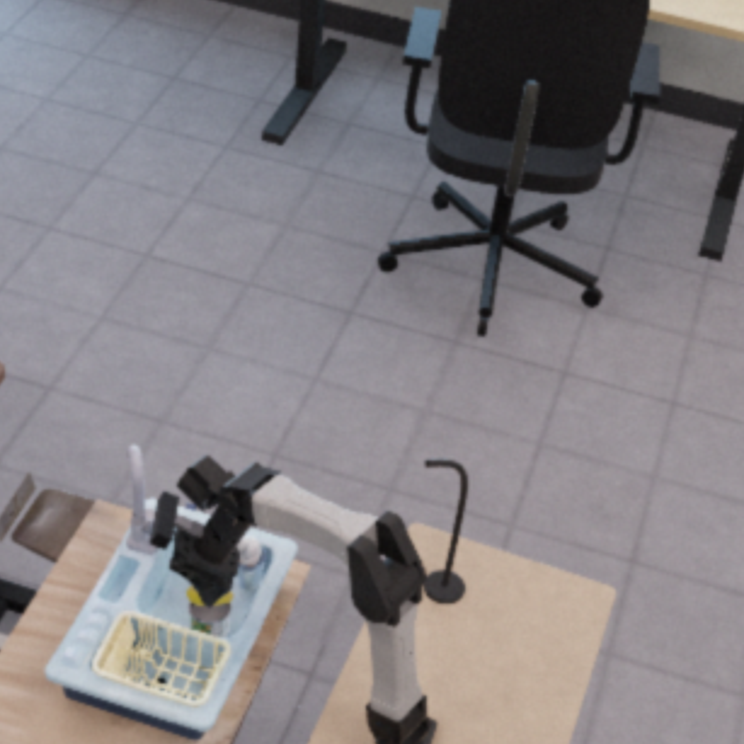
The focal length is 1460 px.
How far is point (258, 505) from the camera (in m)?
2.033
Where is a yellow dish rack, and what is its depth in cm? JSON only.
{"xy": [117, 643], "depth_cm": 221.2}
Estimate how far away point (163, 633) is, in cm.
225.5
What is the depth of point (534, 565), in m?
2.559
